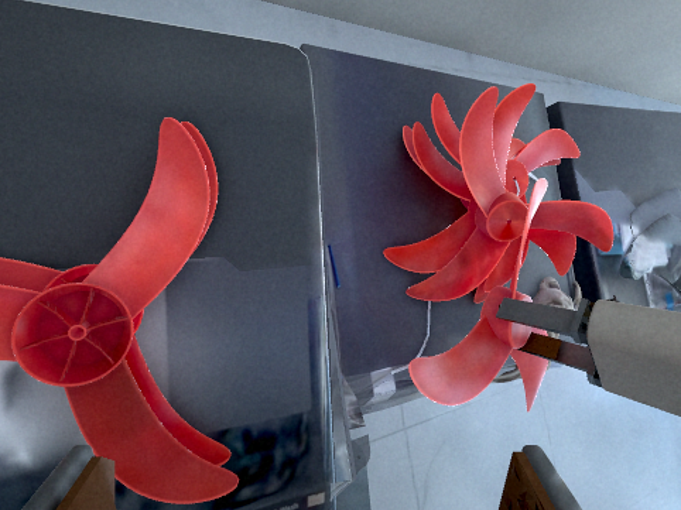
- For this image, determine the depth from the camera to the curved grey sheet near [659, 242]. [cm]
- Approximately 94.1 centimeters.
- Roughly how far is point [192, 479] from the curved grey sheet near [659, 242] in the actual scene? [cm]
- Approximately 108.3 centimeters.
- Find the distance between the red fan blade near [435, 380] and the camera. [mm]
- Approximately 389 millimeters.
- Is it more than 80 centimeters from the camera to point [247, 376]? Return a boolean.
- False
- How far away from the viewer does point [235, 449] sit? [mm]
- Approximately 412 millimeters.
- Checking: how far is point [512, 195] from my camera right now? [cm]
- Approximately 59.9 centimeters.
